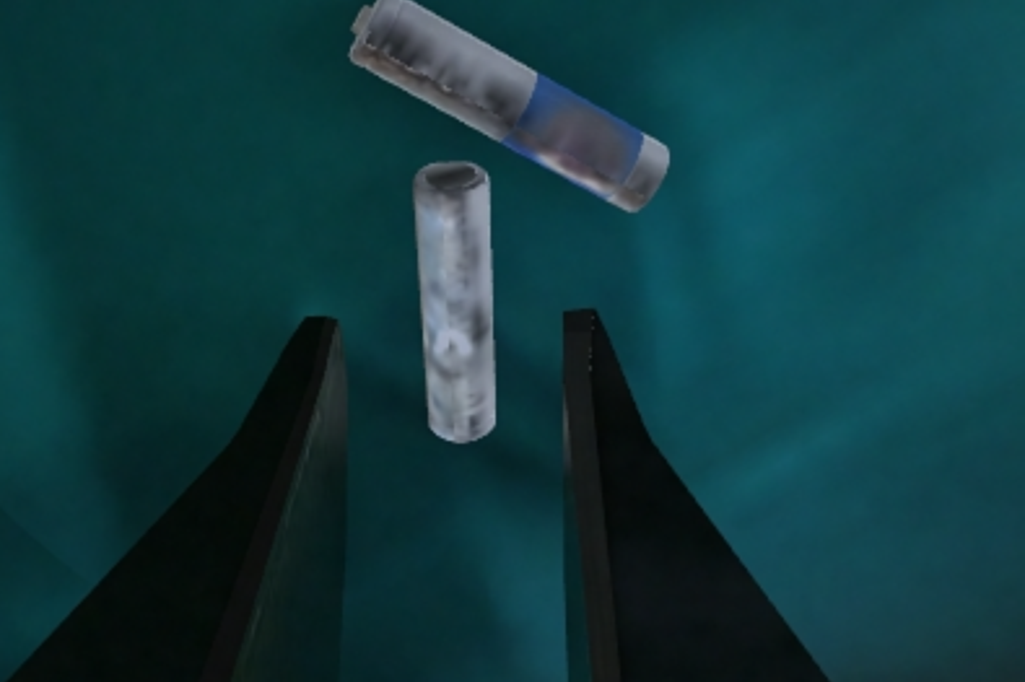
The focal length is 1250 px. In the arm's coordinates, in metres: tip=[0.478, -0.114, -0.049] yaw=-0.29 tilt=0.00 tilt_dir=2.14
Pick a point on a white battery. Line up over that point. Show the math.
White battery: at (445, 252)
Where the gripper would land: (462, 365)
Error right in the picture ≈ -0.002 m
Error up in the picture ≈ 0.018 m
Picture right, in the arm's axes = (cos(yaw), sin(yaw)) = (cos(-0.29), sin(-0.29)) = (0.958, -0.286)
Picture up, in the arm's axes = (-sin(yaw), cos(yaw)) = (0.286, 0.958)
Move = error right * picture right + error up * picture up = -0.002 * (0.958, -0.286) + 0.018 * (0.286, 0.958) = (0.003, 0.018) m
Target = tip + move = (0.478, -0.114) + (0.003, 0.018) = (0.481, -0.096) m
Distance to move = sqrt(0.003^2 + 0.018^2) = 0.018 m
Already lined up (within 0.02 m)? 0.018 < 0.02, so yes
